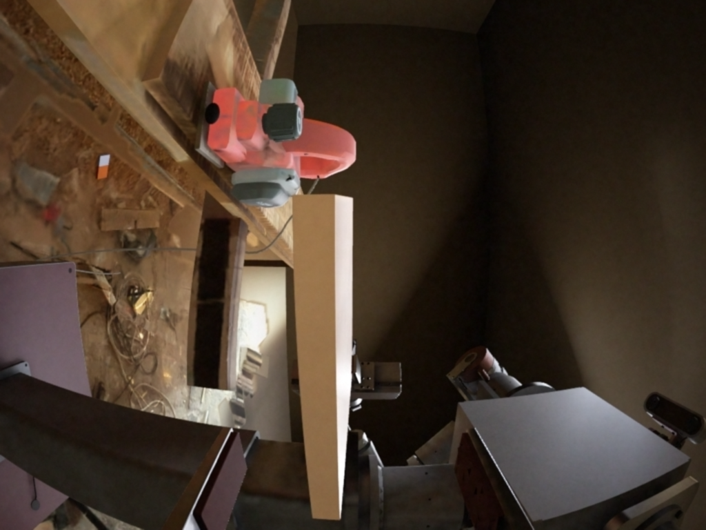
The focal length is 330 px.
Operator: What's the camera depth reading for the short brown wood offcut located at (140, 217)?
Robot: 1308 millimeters.
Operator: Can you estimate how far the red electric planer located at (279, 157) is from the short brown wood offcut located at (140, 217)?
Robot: 1306 millimeters.
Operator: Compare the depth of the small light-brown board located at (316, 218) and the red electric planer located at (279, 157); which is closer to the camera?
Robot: The small light-brown board.
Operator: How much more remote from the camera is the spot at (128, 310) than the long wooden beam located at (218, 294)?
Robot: 710 millimeters.
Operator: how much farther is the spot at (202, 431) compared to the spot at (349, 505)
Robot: 113 millimeters.
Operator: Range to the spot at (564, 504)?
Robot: 226 millimeters.
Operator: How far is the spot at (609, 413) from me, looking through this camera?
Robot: 382 millimeters.
